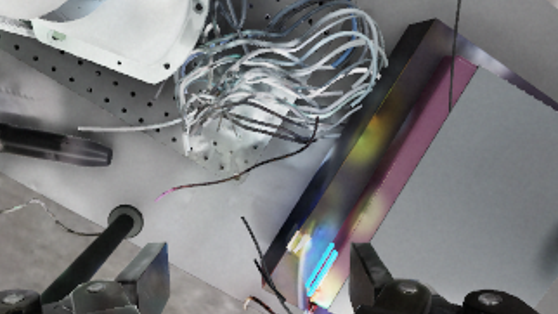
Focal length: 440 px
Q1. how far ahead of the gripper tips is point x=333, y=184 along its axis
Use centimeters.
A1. Around 39.6 cm.

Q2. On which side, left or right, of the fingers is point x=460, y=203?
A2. Right.

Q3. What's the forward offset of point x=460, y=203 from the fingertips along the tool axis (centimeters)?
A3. Around 36.0 cm.

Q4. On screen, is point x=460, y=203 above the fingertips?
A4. Yes.

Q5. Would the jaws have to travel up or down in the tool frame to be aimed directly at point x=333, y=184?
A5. Down.

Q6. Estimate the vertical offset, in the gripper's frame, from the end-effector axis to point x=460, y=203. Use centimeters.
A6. Down: 7.1 cm.

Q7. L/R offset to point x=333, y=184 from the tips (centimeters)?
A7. Right: 8.3 cm.

